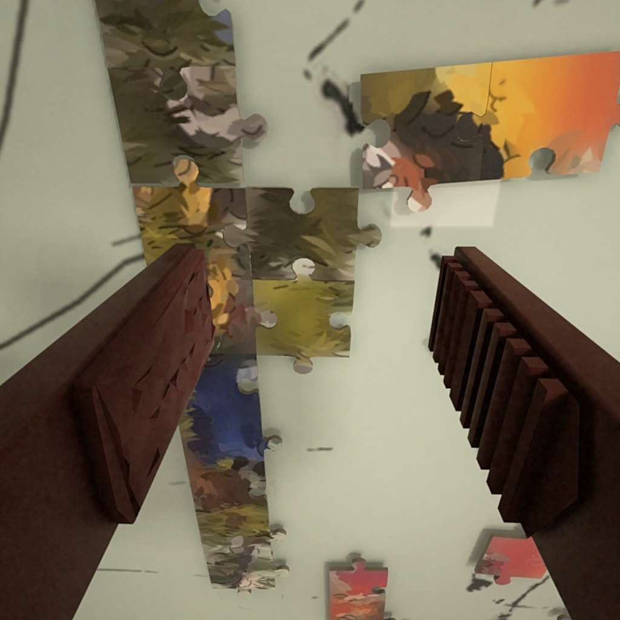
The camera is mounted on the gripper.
(1) Quick one: the surface at x=118, y=356 nearer the lens than the olive puzzle strip near x=133, y=27? Answer yes or no.
Solution: yes
(2) Could you estimate how far the orange yellow puzzle strip near x=430, y=123 is from the camera? A rough figure will do.
Solution: around 0.10 m
(3) Please report the distance between the lens and the surface at x=295, y=266. A rough figure will do.
Solution: around 0.12 m
(4) How distant is the surface at x=118, y=356 from the orange yellow puzzle strip near x=430, y=123? A rough figure will do.
Solution: around 0.09 m
(5) Report the depth value at the surface at x=148, y=34. A rough figure will do.
Solution: around 0.10 m
(6) What is the Euclidean distance between the surface at x=295, y=266 and the olive puzzle strip near x=133, y=27? A rough figure will do.
Solution: around 0.07 m
